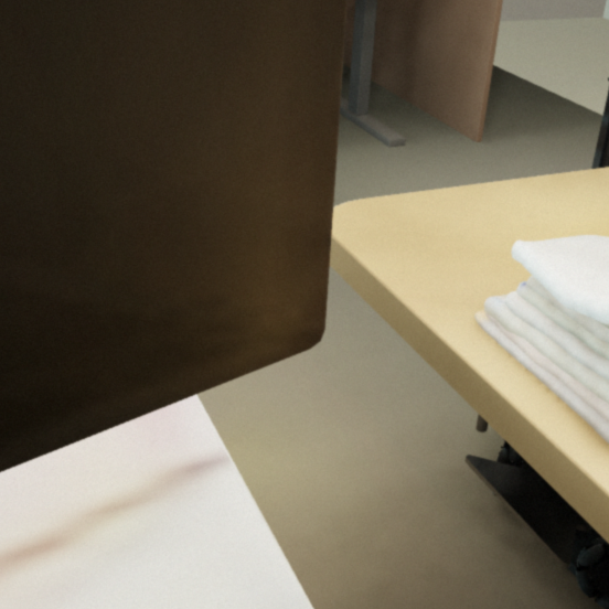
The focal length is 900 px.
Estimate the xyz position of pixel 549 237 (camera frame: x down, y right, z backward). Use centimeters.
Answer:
(-6.3, 23.1, -84.1)

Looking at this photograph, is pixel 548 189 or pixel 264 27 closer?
pixel 264 27

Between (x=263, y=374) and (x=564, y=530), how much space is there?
2.569 ft

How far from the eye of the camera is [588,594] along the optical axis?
4.542ft

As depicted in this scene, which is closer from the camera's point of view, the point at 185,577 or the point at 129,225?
the point at 129,225

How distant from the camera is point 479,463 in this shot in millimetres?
1504

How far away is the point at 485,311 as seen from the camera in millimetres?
682

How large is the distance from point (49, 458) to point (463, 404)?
4.952 feet

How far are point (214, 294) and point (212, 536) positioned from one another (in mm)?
186

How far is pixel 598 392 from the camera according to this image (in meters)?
0.57

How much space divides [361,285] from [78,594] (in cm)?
44.9

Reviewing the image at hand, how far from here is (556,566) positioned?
148.2 cm

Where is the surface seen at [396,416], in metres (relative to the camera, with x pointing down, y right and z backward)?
(0.229, 0.188, -1.835)

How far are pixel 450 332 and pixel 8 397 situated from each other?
48.7cm

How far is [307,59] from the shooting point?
0.26m

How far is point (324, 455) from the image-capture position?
1716mm

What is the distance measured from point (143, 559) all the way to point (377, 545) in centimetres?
117.0

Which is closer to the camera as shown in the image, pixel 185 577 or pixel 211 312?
pixel 211 312

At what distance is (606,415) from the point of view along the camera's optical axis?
1.856 ft

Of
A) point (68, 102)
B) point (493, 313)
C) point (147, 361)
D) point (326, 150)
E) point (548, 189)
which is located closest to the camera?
point (68, 102)

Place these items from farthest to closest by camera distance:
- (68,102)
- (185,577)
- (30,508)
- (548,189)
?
(548,189)
(30,508)
(185,577)
(68,102)

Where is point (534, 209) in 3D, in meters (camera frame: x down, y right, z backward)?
(-0.096, 0.231, -0.901)

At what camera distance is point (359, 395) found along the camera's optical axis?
189.5 centimetres
